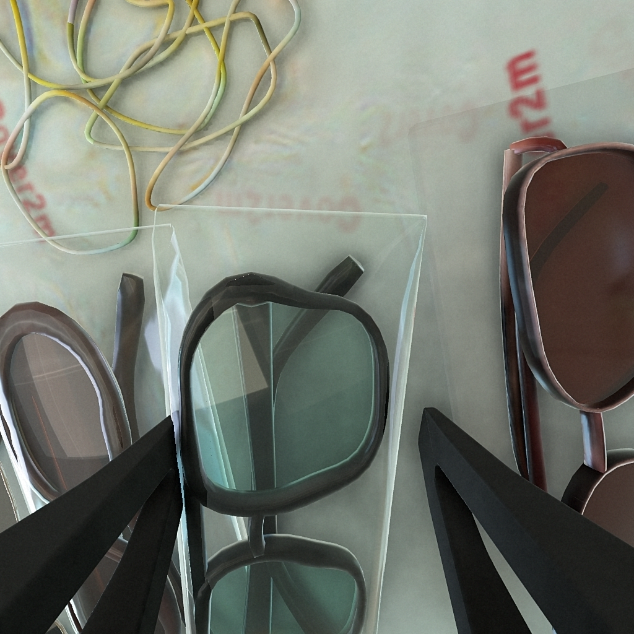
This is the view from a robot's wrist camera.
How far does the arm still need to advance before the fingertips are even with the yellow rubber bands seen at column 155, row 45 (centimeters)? approx. 5.9 centimeters
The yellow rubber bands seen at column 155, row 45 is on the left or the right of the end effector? left
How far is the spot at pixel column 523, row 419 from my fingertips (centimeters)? approx. 6.6 centimeters
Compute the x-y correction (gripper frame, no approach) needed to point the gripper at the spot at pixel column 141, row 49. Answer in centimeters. left by 4.8 centimeters; up by 9.1 centimeters
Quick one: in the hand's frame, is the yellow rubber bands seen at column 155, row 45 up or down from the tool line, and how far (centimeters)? up by 9.2 centimeters
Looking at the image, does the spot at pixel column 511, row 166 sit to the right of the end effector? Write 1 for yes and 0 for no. 1
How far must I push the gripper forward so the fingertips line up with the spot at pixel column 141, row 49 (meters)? approx. 0.061 meters
